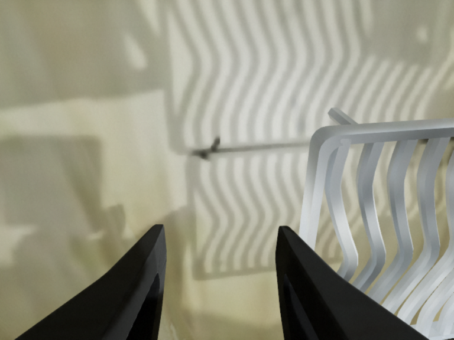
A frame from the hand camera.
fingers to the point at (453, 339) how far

32.0 cm

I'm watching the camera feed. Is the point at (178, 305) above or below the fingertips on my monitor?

below

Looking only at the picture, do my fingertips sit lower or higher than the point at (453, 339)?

higher

